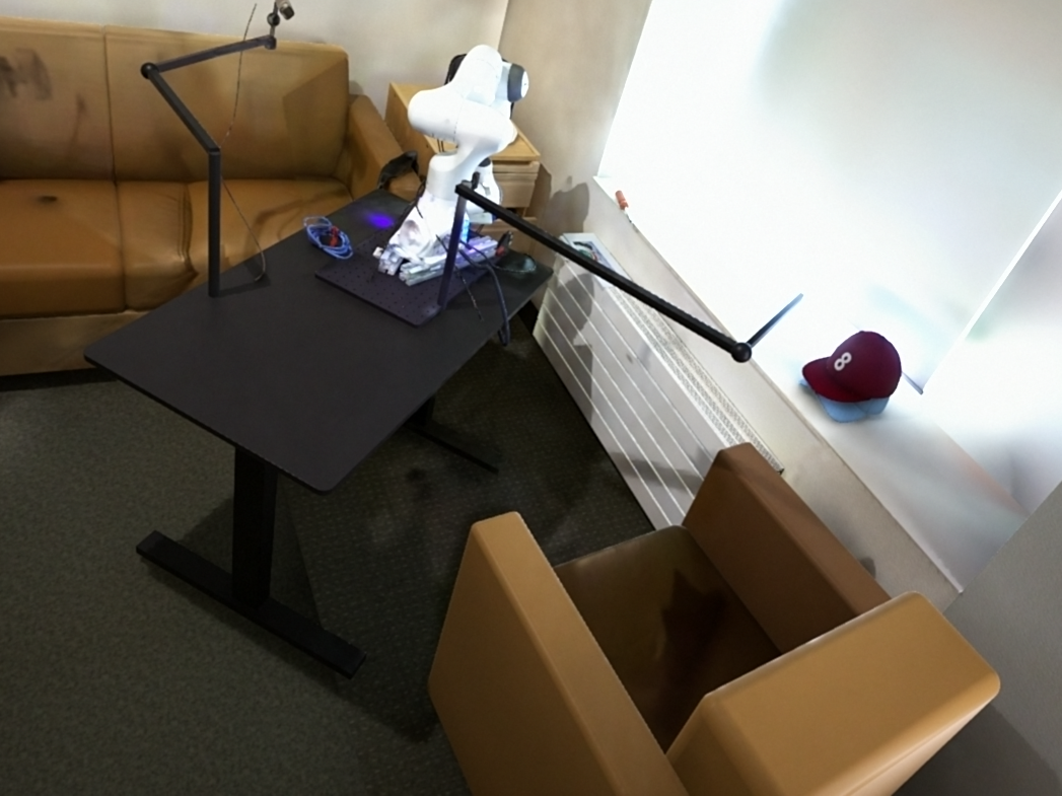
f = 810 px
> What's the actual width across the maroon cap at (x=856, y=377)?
Probably around 0.16 m.
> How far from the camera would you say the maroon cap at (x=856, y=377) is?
1.99 m or so.
